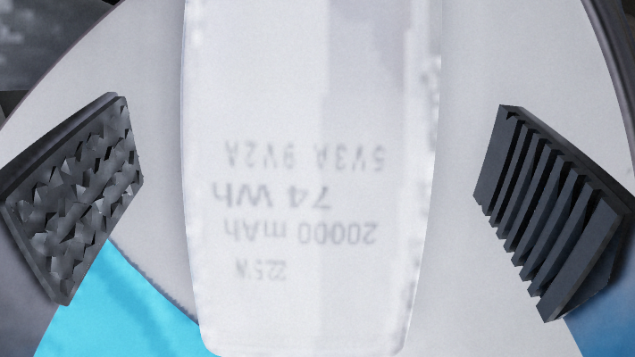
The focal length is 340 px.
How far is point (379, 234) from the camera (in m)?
0.086
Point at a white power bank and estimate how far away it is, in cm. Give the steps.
Position in the image: (330, 221)
Edge pixels: (180, 114), (437, 124)
Size in the image = sqrt((437 - 180)**2 + (124 - 114)**2) = 257 px
Actual size ~ 6.5 cm
Depth = focal length * actual size / size in the image = 340 * 6.5 / 257 = 8.6 cm
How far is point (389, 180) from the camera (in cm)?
8.4
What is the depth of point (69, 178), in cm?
4.4
